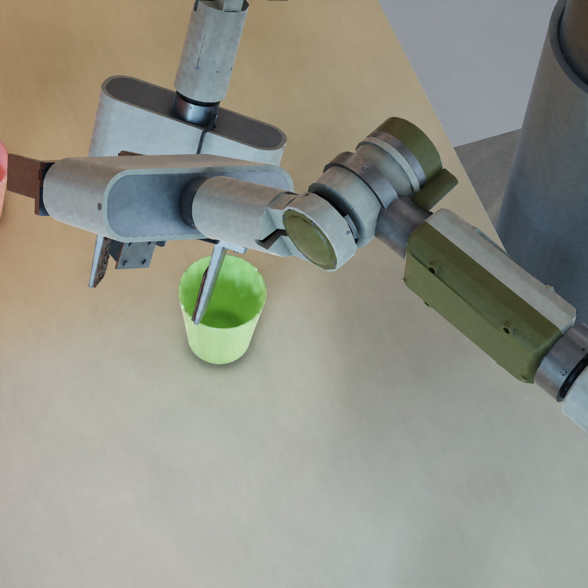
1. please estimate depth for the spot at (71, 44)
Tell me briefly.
The camera is 2.14 meters from the spot at (71, 44).
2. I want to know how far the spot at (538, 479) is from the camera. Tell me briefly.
It's about 1.93 meters away.
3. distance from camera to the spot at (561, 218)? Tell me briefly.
About 2.06 meters.
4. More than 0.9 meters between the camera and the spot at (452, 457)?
Yes.
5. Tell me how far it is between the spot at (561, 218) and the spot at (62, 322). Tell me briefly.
About 0.46 meters, straight-line.
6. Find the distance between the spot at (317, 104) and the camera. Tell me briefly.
About 2.12 meters from the camera.
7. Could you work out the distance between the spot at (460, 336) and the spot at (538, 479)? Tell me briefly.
~0.15 meters
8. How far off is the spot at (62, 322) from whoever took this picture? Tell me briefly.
It's 1.98 meters away.
